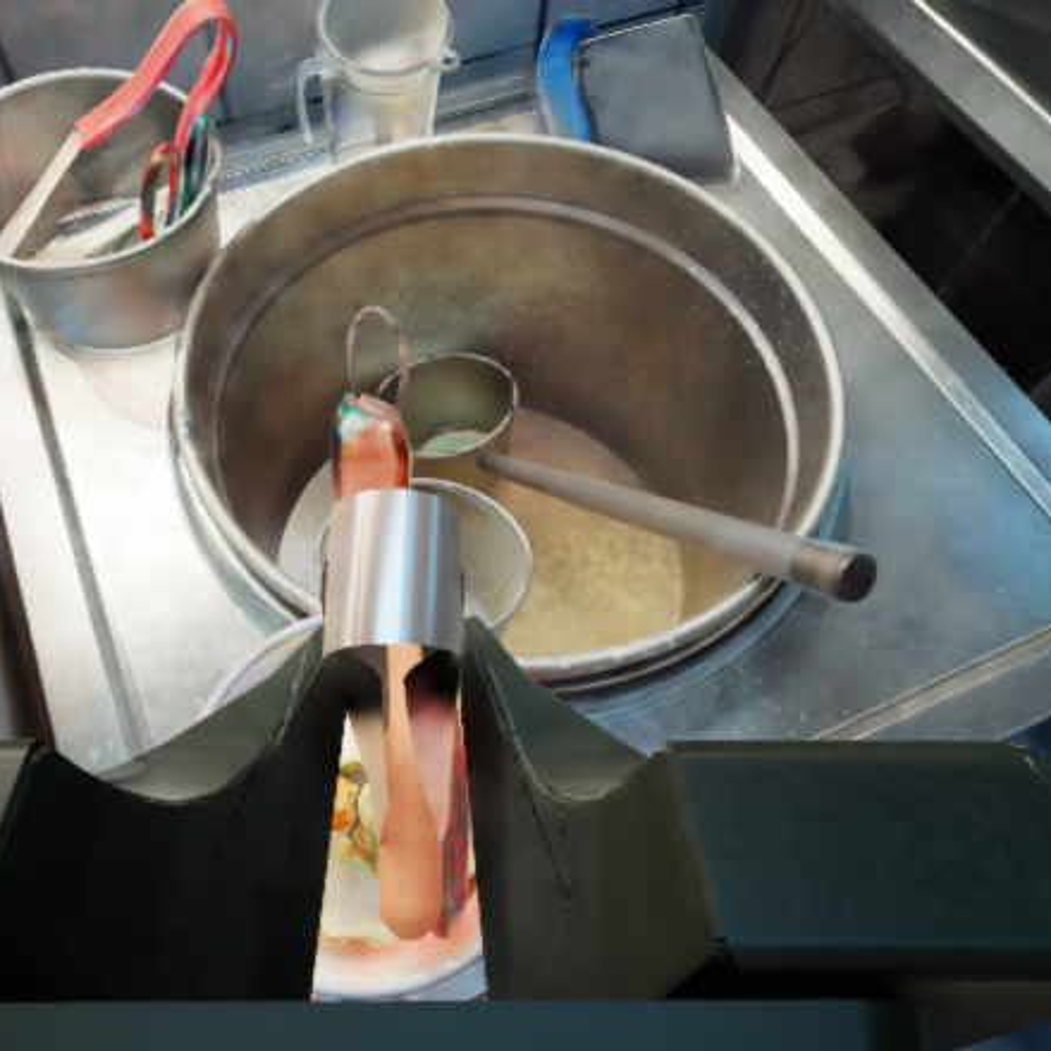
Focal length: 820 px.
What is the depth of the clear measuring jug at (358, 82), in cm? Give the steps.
Actual size ≈ 10.0 cm
Edges: (293, 82), (439, 82)
Size in pixels = 439 - 293 = 146 px
Distance from the camera = focal length * actual size / size in pixels = 820 * 10.0 / 146 = 56.2 cm
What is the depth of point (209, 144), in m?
0.502
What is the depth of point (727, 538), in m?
0.451
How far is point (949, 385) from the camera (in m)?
0.560
